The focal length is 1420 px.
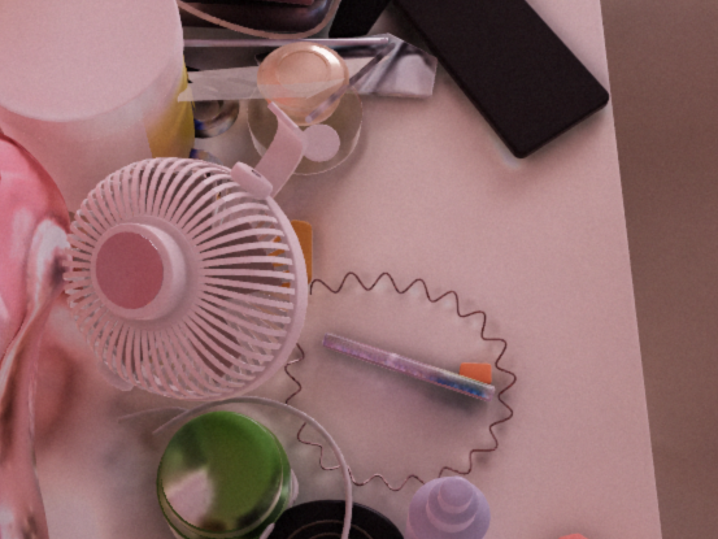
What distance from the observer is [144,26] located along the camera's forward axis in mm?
758

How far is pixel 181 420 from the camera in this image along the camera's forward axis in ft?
2.58

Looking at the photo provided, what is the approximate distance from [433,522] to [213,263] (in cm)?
15.9

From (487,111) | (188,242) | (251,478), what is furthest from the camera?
(487,111)

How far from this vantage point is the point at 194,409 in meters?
0.79

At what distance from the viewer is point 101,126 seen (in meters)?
0.75

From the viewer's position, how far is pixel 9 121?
2.472 feet

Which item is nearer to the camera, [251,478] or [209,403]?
[251,478]

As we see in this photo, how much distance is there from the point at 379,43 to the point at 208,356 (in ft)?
1.00

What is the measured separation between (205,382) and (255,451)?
75 mm

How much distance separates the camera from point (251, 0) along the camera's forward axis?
2.909 ft

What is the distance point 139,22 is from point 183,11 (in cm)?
13.5

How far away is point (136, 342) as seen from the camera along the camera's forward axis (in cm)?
68.9

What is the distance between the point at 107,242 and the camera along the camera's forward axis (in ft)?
2.23

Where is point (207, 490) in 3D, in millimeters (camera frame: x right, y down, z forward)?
(-79, 115, 738)

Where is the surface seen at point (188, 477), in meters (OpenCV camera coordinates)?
(-0.089, 0.109, 0.741)

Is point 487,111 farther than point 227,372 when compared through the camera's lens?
Yes
